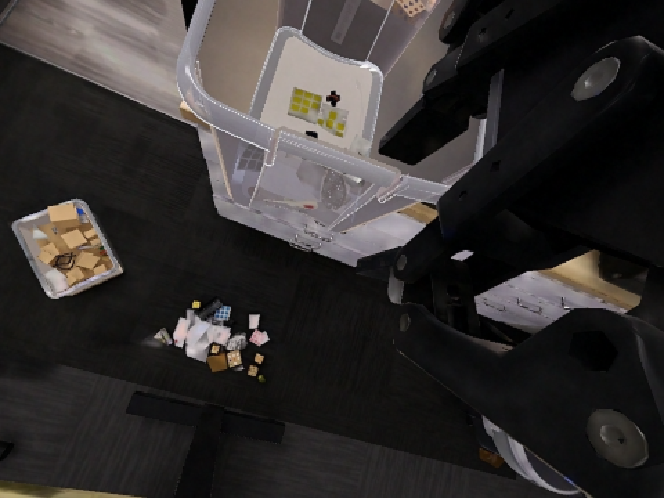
the depth at the spot at pixel (64, 459)? Tell me briefly.
I'd estimate 101.8 cm.
Range to the spot at pixel (450, 275)? Tell me briefly.
Its depth is about 8.9 cm.
Which is farther out, the spot at pixel (56, 428) or the spot at pixel (595, 125)? Tell me briefly.
Farther: the spot at pixel (56, 428)
How much distance lies between the spot at pixel (450, 275) and the spot at pixel (56, 428), point to point? Tell me briefly.
About 157.8 cm, straight-line.
Figure out whether the spot at pixel (406, 139) or the spot at pixel (96, 289) is nearer the camera. Tell me briefly.
The spot at pixel (406, 139) sits closer.
